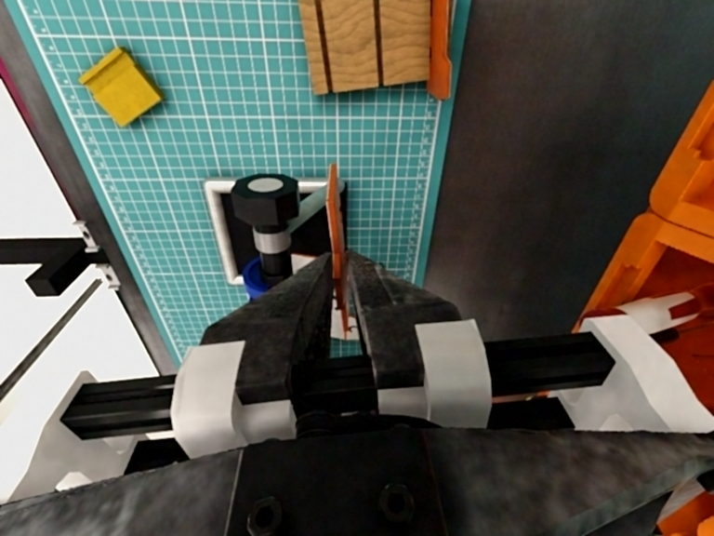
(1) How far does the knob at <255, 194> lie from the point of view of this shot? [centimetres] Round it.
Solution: about 19 cm
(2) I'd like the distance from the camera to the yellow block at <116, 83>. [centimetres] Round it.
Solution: about 24 cm
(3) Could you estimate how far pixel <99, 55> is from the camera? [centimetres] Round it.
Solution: about 23 cm
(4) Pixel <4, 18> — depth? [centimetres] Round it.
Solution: about 22 cm
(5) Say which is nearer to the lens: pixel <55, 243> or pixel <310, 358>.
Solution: pixel <310, 358>
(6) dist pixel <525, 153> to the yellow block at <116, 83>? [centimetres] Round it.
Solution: about 32 cm
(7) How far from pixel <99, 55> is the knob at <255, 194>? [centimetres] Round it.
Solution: about 17 cm
